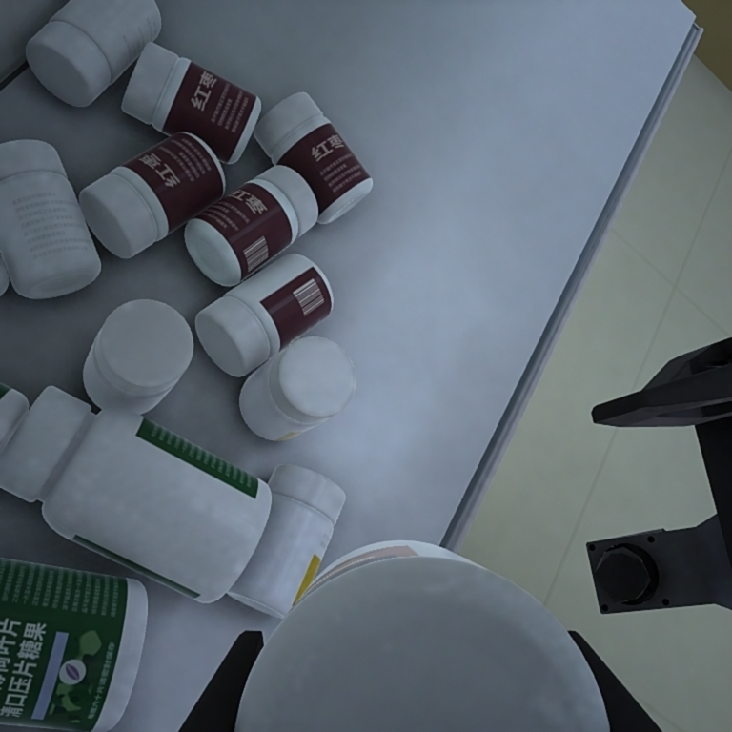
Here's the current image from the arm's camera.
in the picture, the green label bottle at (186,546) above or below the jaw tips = above
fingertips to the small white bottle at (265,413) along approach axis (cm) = 17
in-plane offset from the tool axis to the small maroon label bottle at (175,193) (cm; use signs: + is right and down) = -8, +0
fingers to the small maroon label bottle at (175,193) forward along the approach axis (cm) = 22
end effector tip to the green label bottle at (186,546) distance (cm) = 15
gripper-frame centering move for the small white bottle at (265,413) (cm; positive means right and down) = -5, +7
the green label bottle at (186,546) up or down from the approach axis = down
